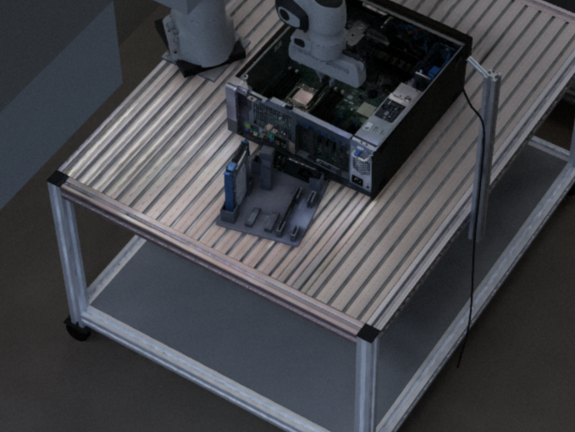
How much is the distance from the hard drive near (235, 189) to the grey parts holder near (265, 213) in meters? 0.1 metres
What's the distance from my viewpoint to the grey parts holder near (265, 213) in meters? 4.4 metres
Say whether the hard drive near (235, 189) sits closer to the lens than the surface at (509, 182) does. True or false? true
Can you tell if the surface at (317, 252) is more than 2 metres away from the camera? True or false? true
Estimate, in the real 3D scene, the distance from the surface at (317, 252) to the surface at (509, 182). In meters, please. 1.0 metres
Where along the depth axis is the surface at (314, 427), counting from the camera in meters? 4.6 metres
